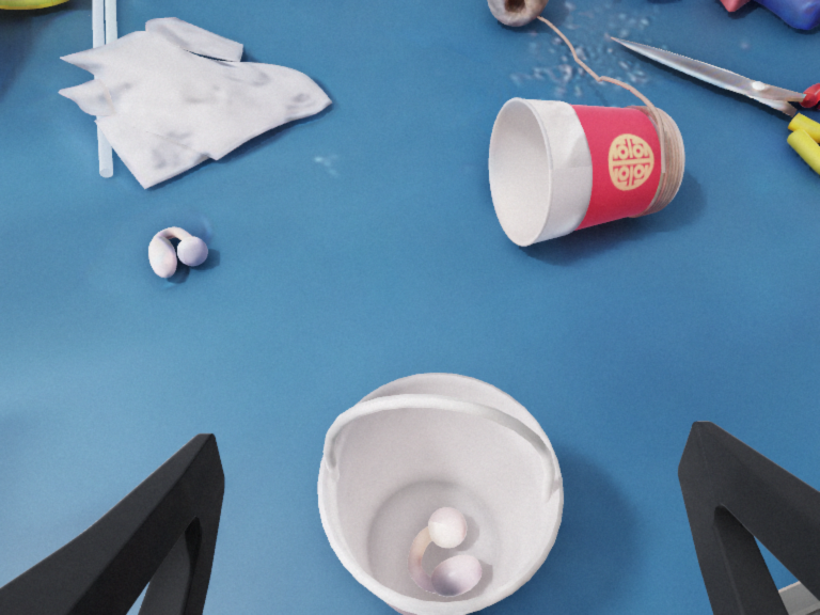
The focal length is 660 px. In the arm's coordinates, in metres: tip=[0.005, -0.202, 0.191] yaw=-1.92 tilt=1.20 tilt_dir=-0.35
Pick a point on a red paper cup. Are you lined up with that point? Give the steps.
Red paper cup: at (590, 178)
Going straight down, the gripper lands at: (430, 602)
Gap right in the picture ~ 0.076 m
Gap up in the picture ~ 0.176 m
Picture right, in the arm's axes = (cos(yaw), sin(yaw)) = (cos(-1.92), sin(-1.92)) = (-0.342, -0.940)
Picture up, in the arm's axes = (-sin(yaw), cos(yaw)) = (0.940, -0.342)
Move = gap right * picture right + gap up * picture up = 0.076 * (-0.342, -0.940) + 0.176 * (0.940, -0.342) = (0.139, -0.132) m
Target = tip + move = (0.005, -0.202) + (0.139, -0.132) = (0.144, -0.334) m
Length of the move = sqrt(0.139**2 + (-0.132)**2) = 0.192 m
Lined up (within 0.02 m)? 0.192 >= 0.02, so no
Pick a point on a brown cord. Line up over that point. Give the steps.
Brown cord: at (661, 128)
Going straight down, the gripper lands at: (430, 602)
Gap right in the picture ~ 0.110 m
Gap up in the picture ~ 0.197 m
Picture right, in the arm's axes = (cos(yaw), sin(yaw)) = (cos(-1.92), sin(-1.92)) = (-0.342, -0.940)
Picture up, in the arm's axes = (-sin(yaw), cos(yaw)) = (0.940, -0.342)
Move = gap right * picture right + gap up * picture up = 0.110 * (-0.342, -0.940) + 0.197 * (0.940, -0.342) = (0.148, -0.171) m
Target = tip + move = (0.005, -0.202) + (0.148, -0.171) = (0.153, -0.373) m
Length of the move = sqrt(0.148**2 + (-0.171)**2) = 0.226 m
Lined up to begin with (within 0.02 m)? 0.226 >= 0.02, so no
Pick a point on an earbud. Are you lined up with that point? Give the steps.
Earbud: at (189, 256)
Going straight down, the gripper lands at: (430, 602)
Gap right in the picture ~ -0.121 m
Gap up in the picture ~ 0.162 m
Picture right, in the arm's axes = (cos(yaw), sin(yaw)) = (cos(-1.92), sin(-1.92)) = (-0.342, -0.940)
Picture up, in the arm's axes = (-sin(yaw), cos(yaw)) = (0.940, -0.342)
Move = gap right * picture right + gap up * picture up = -0.121 * (-0.342, -0.940) + 0.162 * (0.940, -0.342) = (0.194, 0.058) m
Target = tip + move = (0.005, -0.202) + (0.194, 0.058) = (0.199, -0.144) m
Length of the move = sqrt(0.194**2 + 0.058**2) = 0.202 m
Lined up (within 0.02 m)? 0.202 >= 0.02, so no
